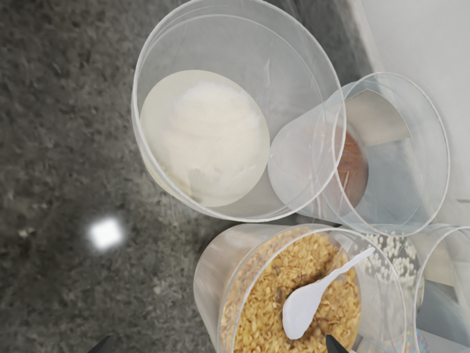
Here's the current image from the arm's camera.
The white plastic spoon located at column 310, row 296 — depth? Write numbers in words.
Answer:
two hundred sixty-five millimetres
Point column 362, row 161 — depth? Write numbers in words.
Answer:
four hundred four millimetres
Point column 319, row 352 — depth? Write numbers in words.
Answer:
two hundred sixty-eight millimetres
